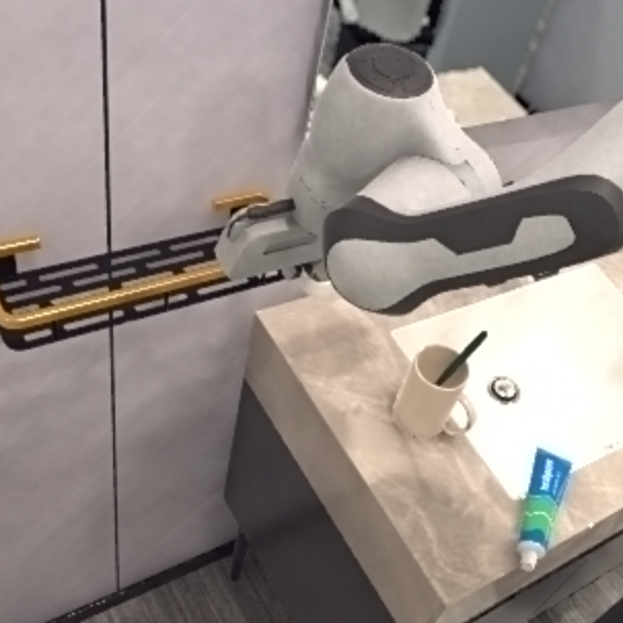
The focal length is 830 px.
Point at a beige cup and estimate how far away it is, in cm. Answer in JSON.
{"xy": [422, 395], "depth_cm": 106.2}
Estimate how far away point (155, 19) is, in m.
0.759
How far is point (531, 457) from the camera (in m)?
1.335
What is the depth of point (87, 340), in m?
1.038
